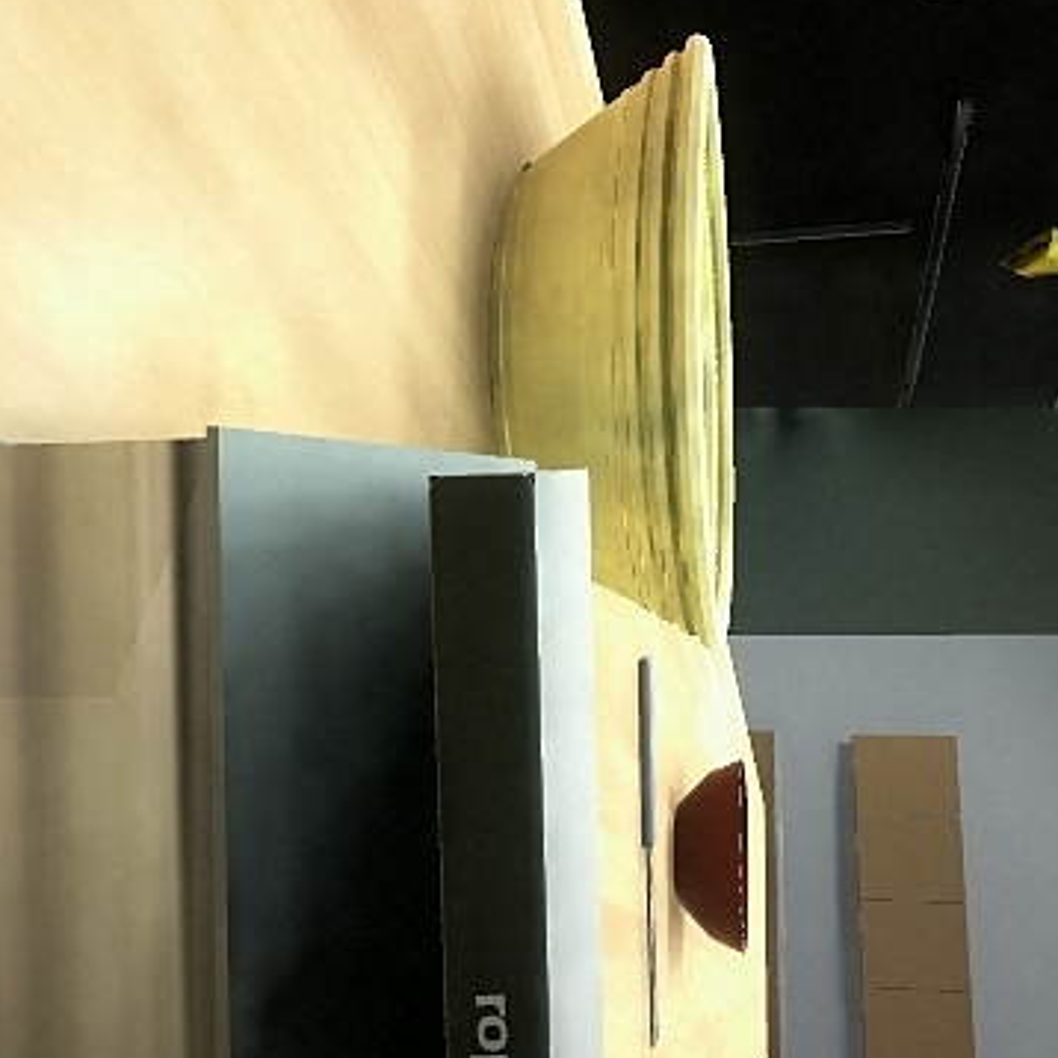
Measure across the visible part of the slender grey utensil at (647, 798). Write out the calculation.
Physical size ≈ 22.8 cm
Edges: (645, 656), (653, 1048)
Size in pixels = √((653 - 645)² + (1048 - 656)²) = 392 px
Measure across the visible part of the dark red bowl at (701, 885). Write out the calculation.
Physical size ≈ 11.6 cm
Edges: (710, 772), (710, 939)
Size in pixels = 939 - 772 = 167 px
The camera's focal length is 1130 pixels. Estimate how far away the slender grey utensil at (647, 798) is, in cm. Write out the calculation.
Depth = focal length × physical size / size in pixels = 1130 × 22.8 / 392 = 65.7 cm
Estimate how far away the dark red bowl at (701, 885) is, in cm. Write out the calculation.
Depth = focal length × physical size / size in pixels = 1130 × 11.6 / 167 = 78.5 cm
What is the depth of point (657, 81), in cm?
34.7
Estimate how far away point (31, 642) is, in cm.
11.8
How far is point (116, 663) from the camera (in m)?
0.117
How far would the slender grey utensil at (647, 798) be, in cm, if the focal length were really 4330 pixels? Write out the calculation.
Depth = focal length × physical size / size in pixels = 4330 × 22.8 / 392 = 251.8 cm
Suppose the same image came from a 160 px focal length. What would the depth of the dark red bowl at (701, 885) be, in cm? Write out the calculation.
Depth = focal length × physical size / size in pixels = 160 × 11.6 / 167 = 11.1 cm
